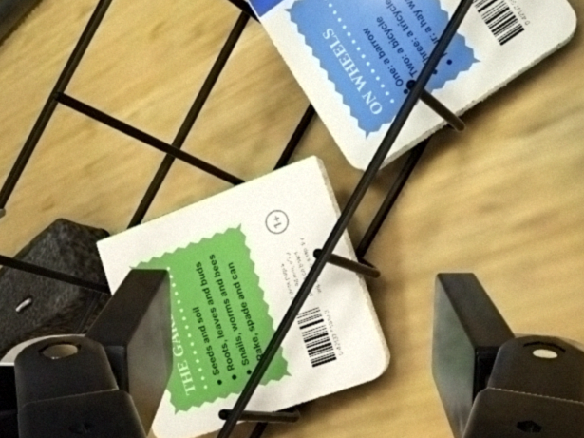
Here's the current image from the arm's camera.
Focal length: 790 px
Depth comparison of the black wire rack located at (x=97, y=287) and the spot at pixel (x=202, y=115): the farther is the spot at pixel (x=202, y=115).
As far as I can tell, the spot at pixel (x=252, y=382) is 27.9 centimeters from the camera.
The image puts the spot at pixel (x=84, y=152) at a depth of 45.0 centimeters.
